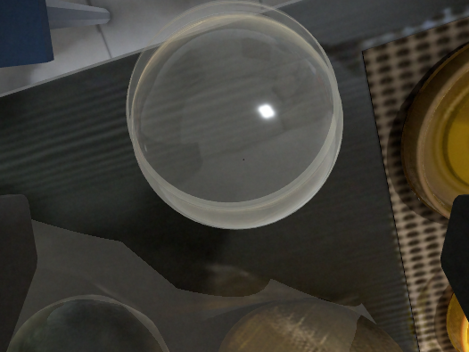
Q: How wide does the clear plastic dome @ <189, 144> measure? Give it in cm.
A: 5.4cm.
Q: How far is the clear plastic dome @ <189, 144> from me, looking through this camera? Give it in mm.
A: 97mm.
